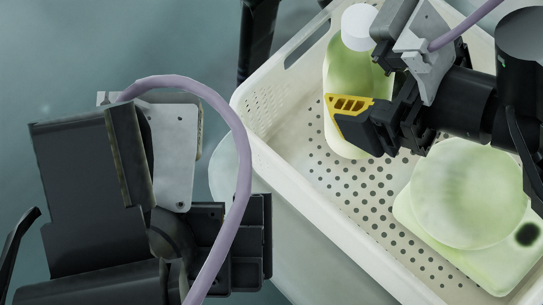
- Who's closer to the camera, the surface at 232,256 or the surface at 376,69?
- The surface at 232,256.
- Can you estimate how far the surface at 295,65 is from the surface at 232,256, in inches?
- 16.2 inches.
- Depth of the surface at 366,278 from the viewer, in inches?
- 36.2 inches.
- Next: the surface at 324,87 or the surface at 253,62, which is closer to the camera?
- The surface at 324,87.
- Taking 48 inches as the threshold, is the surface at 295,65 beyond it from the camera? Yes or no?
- No.
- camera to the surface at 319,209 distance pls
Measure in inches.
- 34.1 inches.
